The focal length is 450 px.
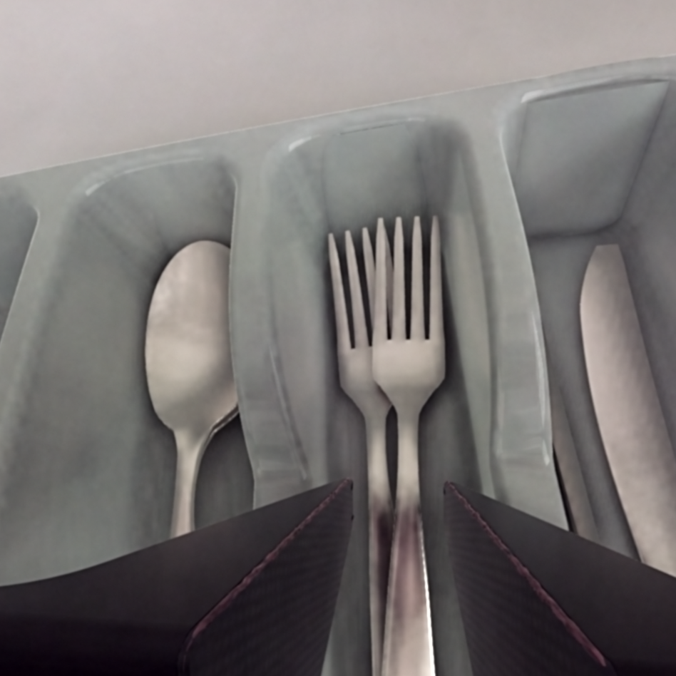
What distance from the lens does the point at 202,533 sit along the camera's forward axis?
0.209ft

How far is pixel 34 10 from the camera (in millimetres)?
320

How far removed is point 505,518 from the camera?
7.3 centimetres

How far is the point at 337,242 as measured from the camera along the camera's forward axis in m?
0.168

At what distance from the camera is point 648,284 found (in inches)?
5.71

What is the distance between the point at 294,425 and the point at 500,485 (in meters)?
0.055

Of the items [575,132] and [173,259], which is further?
[173,259]

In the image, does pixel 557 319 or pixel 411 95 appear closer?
pixel 557 319

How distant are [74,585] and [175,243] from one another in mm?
142

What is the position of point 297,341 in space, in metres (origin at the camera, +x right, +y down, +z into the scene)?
(-0.012, 0.001, 0.130)

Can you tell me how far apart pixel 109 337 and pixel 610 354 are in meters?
0.160

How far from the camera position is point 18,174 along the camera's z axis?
15.0cm

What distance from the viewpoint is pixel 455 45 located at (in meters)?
0.221

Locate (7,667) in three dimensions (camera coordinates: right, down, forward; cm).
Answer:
(-2.7, 2.7, 3.7)

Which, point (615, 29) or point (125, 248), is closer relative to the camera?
point (125, 248)

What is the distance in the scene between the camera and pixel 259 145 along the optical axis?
13.3 centimetres

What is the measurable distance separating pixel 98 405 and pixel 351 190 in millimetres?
105
